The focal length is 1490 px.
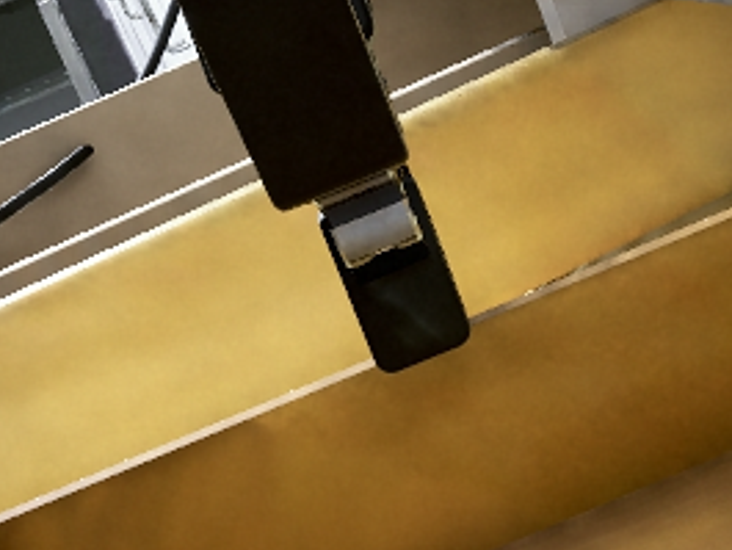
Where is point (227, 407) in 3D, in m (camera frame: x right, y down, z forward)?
(-0.048, 0.046, 0.520)

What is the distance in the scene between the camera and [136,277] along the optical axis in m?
0.504

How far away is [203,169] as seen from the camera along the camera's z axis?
957mm

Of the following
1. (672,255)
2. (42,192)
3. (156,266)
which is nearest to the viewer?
(672,255)

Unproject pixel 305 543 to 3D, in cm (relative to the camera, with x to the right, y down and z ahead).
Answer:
(-1.4, 6.4, 35.9)

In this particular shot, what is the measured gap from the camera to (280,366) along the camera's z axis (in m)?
0.521

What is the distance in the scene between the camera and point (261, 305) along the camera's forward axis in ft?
1.689

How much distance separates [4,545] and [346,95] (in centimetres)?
15.4

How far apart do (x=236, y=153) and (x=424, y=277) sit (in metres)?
0.661

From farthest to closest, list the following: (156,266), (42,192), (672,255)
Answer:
(42,192) > (156,266) > (672,255)

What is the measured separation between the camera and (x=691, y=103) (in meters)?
0.533

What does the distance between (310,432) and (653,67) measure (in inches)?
9.36

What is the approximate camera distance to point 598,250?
538 millimetres

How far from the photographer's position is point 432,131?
1.687ft

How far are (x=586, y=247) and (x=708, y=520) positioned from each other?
0.703 ft

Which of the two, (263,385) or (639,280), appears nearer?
(639,280)

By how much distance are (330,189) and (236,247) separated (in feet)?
0.767

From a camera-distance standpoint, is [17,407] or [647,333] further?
[17,407]

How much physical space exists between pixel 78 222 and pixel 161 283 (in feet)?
1.501

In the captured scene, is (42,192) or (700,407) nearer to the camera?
(700,407)

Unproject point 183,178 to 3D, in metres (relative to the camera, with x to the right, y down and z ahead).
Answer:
(-0.115, -0.061, 0.956)

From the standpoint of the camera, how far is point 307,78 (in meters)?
0.264

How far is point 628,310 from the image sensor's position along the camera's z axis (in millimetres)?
345
